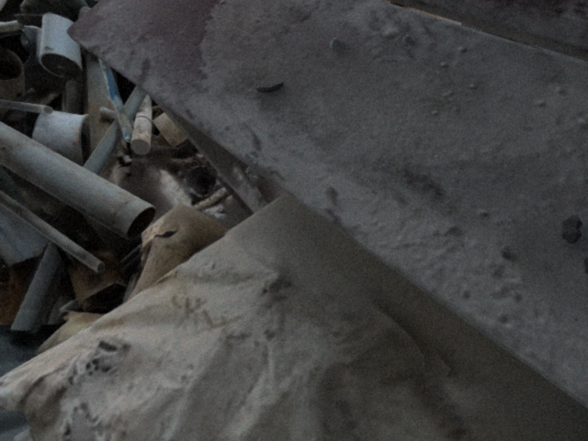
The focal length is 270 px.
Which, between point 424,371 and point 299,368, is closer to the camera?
point 424,371

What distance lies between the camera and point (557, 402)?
163 millimetres

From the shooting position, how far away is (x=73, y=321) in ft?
1.807

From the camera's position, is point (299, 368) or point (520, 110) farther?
point (299, 368)

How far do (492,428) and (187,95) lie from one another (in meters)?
0.315

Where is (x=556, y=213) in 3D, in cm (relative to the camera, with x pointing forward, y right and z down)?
(12.9, 12.7, -0.3)

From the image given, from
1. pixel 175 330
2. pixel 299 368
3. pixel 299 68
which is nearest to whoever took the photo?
pixel 299 68

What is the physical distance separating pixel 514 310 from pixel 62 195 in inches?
33.46

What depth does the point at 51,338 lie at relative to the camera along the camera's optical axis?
0.539 m

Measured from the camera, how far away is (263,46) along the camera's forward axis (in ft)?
0.690

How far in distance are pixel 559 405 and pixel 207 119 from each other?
0.965 ft

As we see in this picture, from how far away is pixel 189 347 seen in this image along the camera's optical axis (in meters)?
0.243

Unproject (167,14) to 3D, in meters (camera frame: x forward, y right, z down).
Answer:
(0.251, -0.118, -0.193)

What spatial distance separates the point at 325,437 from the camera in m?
0.207

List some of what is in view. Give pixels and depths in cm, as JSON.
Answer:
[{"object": "long thin plastic offcut", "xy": [28, 216], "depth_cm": 61.7}, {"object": "pvc pipe offcut", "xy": [107, 212], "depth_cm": 63.7}]

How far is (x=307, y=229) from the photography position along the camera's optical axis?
0.821 ft

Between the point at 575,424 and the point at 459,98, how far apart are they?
215mm

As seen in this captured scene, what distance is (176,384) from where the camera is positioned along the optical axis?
22.1 cm
